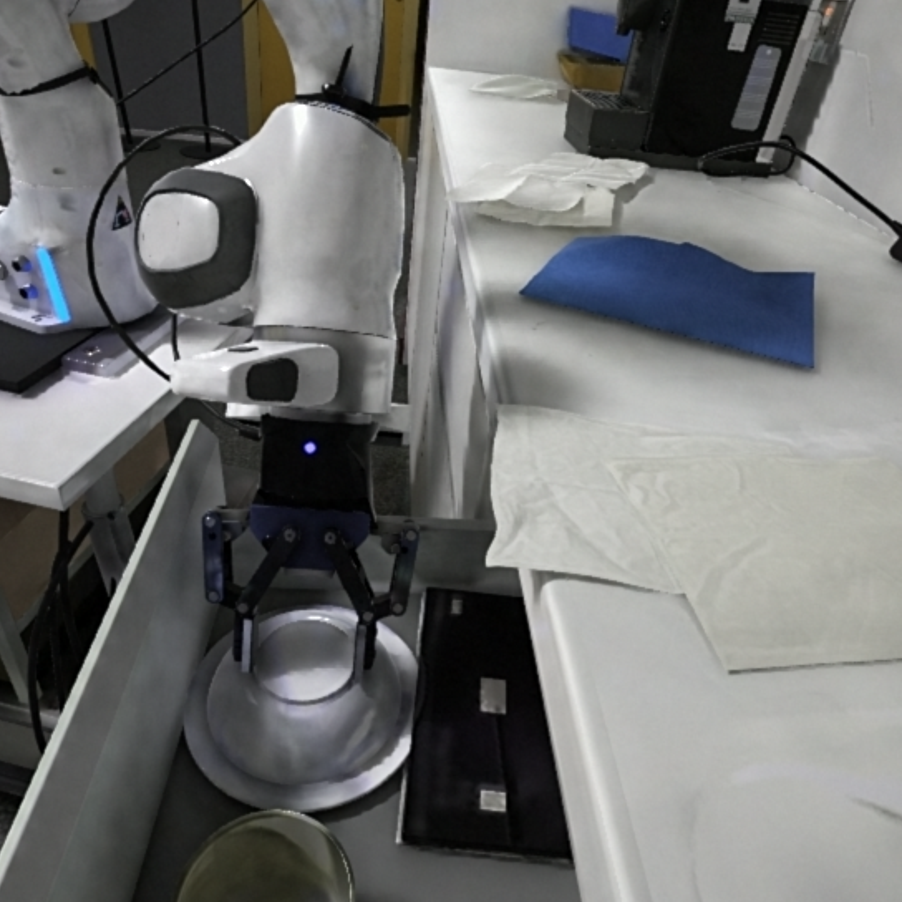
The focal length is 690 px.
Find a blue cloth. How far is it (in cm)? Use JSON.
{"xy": [735, 297], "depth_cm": 65.6}
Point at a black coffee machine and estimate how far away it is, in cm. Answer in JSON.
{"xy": [720, 58], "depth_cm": 101.3}
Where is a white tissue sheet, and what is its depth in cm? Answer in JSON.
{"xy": [887, 567], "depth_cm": 35.9}
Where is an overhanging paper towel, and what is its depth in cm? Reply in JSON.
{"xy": [549, 499], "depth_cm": 38.3}
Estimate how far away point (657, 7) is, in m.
1.042
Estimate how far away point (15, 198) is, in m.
0.709
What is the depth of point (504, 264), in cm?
68.1
